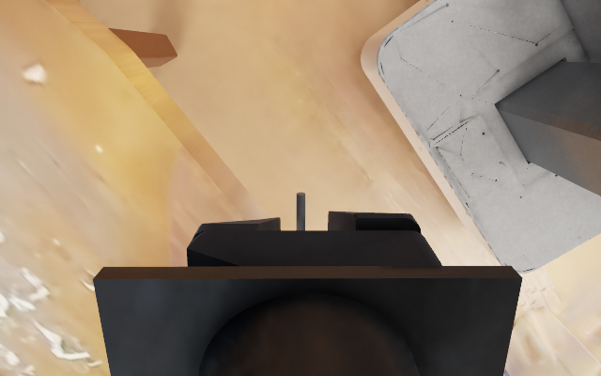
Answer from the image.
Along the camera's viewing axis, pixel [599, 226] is 73.4 cm out.
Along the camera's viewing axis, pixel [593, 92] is 50.8 cm out.
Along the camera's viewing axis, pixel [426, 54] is 64.5 cm out.
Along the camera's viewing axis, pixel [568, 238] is 74.2 cm out.
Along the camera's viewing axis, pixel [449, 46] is 64.1 cm out.
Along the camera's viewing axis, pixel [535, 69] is 65.4 cm out.
